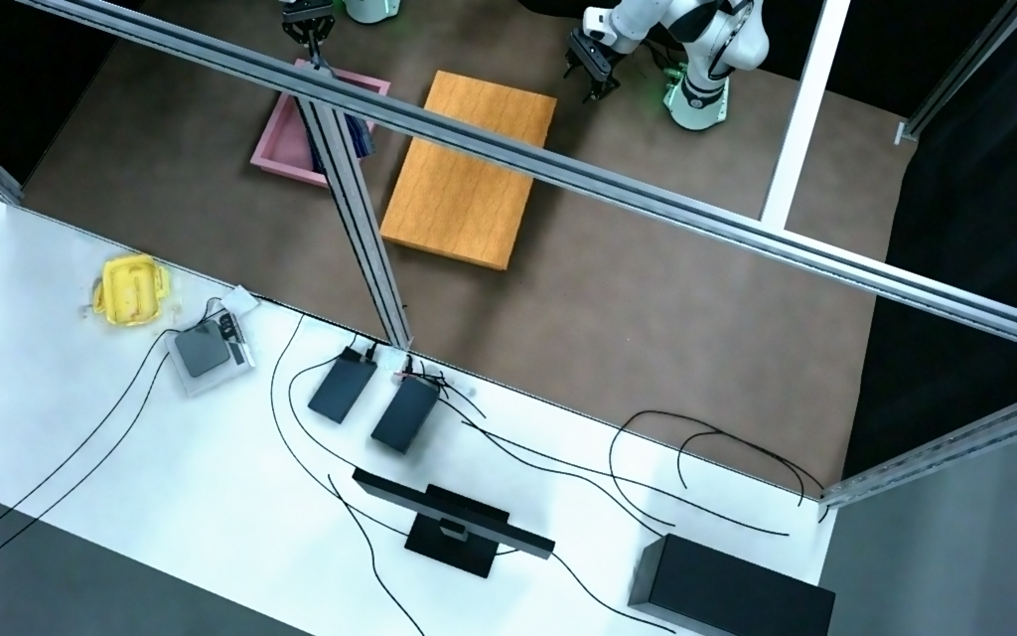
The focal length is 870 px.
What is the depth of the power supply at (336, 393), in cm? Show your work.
True size: about 18.9 cm
Edge pixels: (323, 416), (362, 354)
Size in pixels = sqrt((362 - 323)^2 + (416 - 354)^2) = 73 px
Depth = focal length * true size / size in pixels = 870 * 18.9 / 73 = 225.2 cm
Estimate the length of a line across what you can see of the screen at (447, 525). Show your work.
True size: about 17.1 cm
Edge pixels: (435, 560), (459, 494)
Size in pixels = sqrt((459 - 435)^2 + (560 - 494)^2) = 70 px
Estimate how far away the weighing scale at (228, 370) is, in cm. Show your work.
True size: about 19.2 cm
Edge pixels: (175, 368), (245, 338)
Size in pixels = sqrt((245 - 175)^2 + (368 - 338)^2) = 76 px
Depth = focal length * true size / size in pixels = 870 * 19.2 / 76 = 219.8 cm
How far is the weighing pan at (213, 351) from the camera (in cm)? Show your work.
True size: about 11.4 cm
Edge pixels: (182, 358), (223, 339)
Size in pixels = sqrt((223 - 182)^2 + (358 - 339)^2) = 45 px
Depth = focal length * true size / size in pixels = 870 * 11.4 / 45 = 220.4 cm
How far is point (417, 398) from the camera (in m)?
2.241
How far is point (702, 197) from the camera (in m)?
2.488
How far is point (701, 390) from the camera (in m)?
2.293
